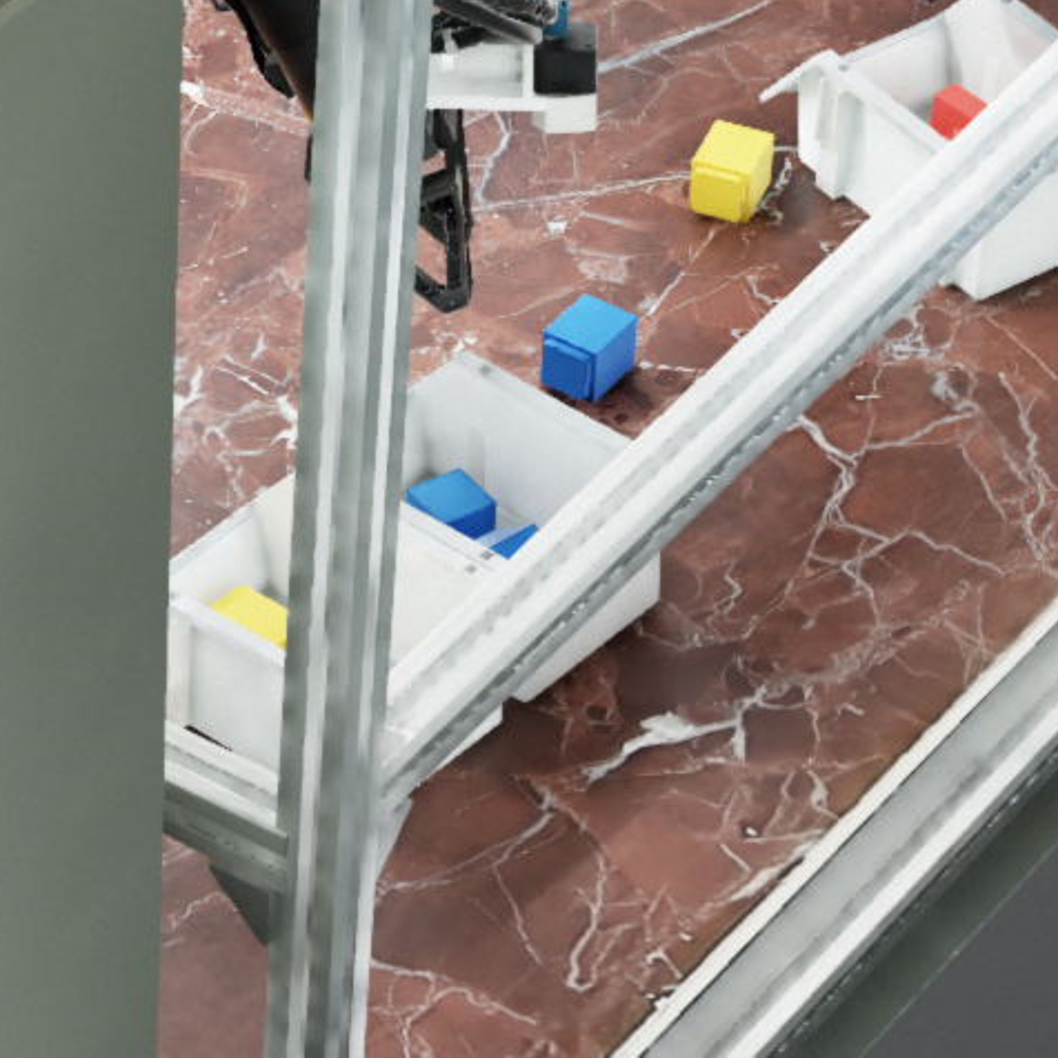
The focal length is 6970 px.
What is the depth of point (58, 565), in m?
2.381
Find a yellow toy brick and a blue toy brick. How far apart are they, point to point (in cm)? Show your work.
Yellow toy brick: at (732, 154), depth: about 361.2 cm
Blue toy brick: at (576, 341), depth: about 348.8 cm
Offset in the image plane: about 13.1 cm
Depth offset = 361.2 - 348.8 = 12.4 cm
Straight-line distance = sqrt(offset in the image plane^2 + depth offset^2) = sqrt(13.1^2 + 12.4^2) = 18.0 cm
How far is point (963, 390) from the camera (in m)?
3.513
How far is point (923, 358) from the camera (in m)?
3.533
